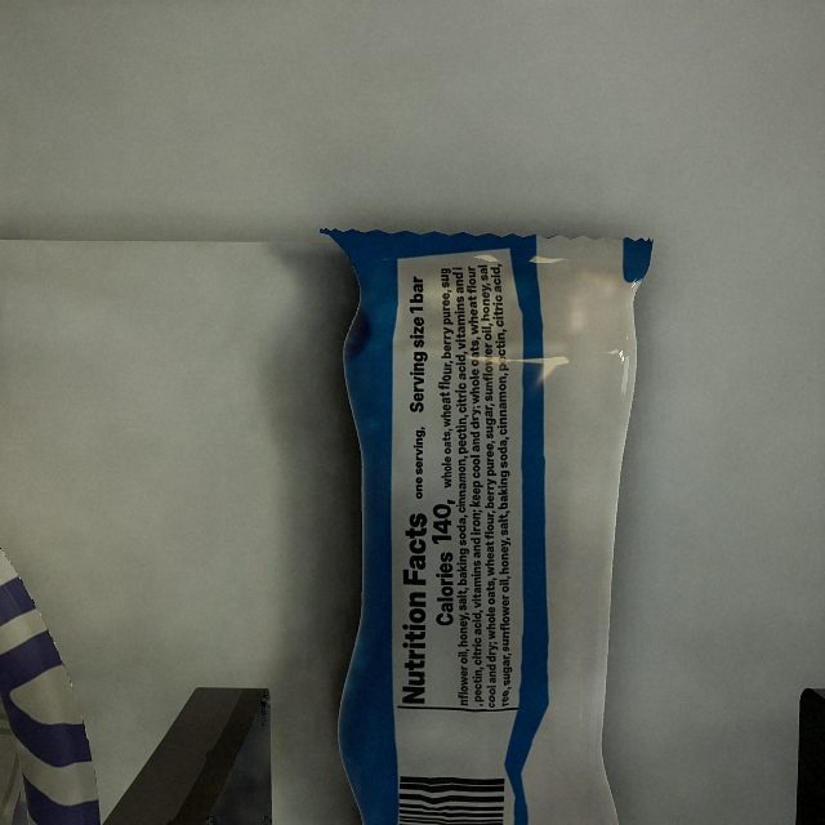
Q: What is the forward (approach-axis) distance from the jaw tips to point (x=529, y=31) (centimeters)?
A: 4.9
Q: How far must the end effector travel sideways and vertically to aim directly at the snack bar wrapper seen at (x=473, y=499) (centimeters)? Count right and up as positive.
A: (-0.3, +2.3)
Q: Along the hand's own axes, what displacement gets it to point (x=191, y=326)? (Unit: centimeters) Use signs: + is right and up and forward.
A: (-4.9, +5.0, +5.1)
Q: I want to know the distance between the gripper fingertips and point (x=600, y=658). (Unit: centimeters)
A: 4.9
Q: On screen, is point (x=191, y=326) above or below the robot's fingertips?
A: above
